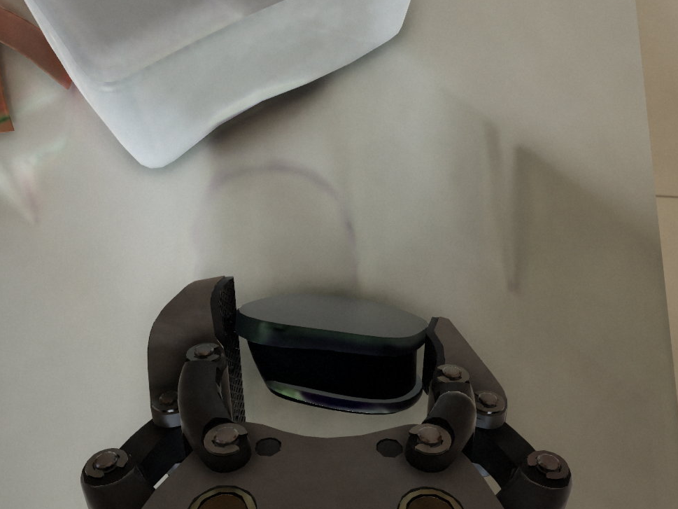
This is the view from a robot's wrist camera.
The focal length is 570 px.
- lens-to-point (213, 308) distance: 16 cm.
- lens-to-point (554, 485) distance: 13 cm.
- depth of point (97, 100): 19 cm.
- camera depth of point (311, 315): 18 cm.
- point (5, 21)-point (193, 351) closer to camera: Point (193, 351).
